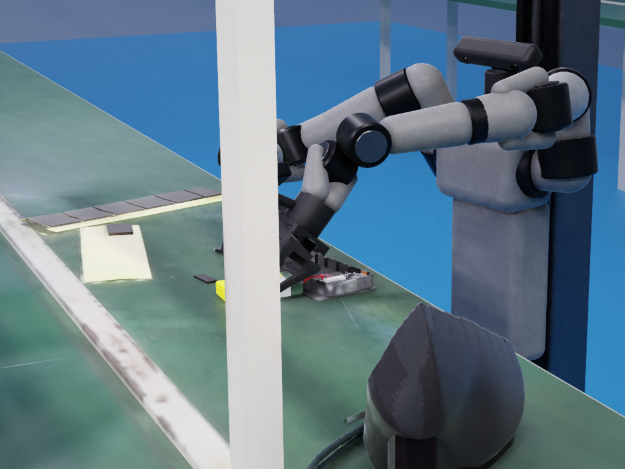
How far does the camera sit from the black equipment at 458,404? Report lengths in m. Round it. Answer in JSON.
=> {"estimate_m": 1.2}
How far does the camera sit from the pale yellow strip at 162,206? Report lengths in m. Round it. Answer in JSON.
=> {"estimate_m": 2.3}
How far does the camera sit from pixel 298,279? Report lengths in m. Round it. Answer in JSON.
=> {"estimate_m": 1.8}
